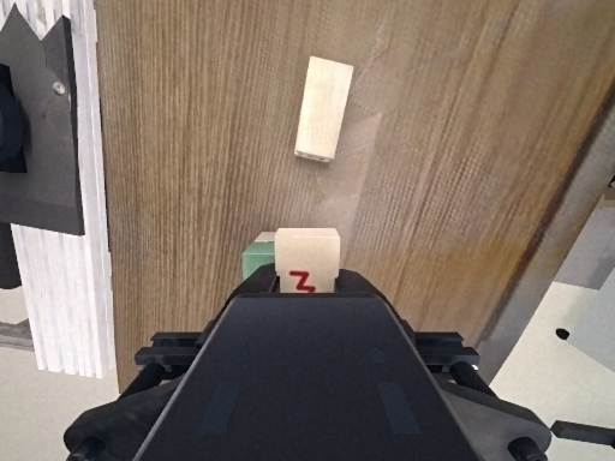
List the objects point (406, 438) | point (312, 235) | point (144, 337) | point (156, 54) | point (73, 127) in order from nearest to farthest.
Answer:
point (406, 438)
point (312, 235)
point (156, 54)
point (73, 127)
point (144, 337)

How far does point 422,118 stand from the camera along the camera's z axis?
17.0cm

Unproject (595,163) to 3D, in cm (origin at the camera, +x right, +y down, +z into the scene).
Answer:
(26.2, -6.1, 18.2)

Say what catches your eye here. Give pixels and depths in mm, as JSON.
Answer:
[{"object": "rectangular block", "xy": [329, 77], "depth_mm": 136}]

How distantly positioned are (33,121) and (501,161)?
1.365ft

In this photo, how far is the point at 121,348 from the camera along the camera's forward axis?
0.234 m

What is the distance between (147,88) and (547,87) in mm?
328

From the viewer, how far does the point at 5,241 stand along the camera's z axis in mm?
274

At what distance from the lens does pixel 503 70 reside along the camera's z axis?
0.161m

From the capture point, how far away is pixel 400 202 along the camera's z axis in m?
0.189

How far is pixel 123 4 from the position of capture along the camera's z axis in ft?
0.491

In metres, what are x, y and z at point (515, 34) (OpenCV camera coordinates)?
(0.161, -0.152, 0.154)

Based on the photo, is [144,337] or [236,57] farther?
[144,337]

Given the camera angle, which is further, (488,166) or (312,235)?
(488,166)

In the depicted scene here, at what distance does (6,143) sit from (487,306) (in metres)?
0.475

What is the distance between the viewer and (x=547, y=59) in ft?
0.520

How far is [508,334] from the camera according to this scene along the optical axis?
232 mm

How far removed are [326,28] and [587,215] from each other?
0.298m
